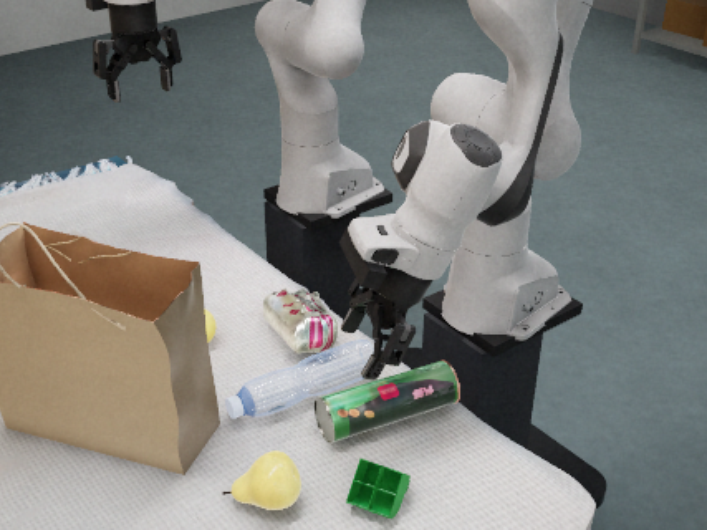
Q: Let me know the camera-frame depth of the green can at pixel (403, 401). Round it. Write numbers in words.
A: One hundred thirty centimetres.
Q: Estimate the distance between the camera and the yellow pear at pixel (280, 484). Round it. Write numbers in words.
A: One hundred fourteen centimetres.
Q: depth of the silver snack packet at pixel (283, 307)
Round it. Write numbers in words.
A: One hundred forty-nine centimetres.
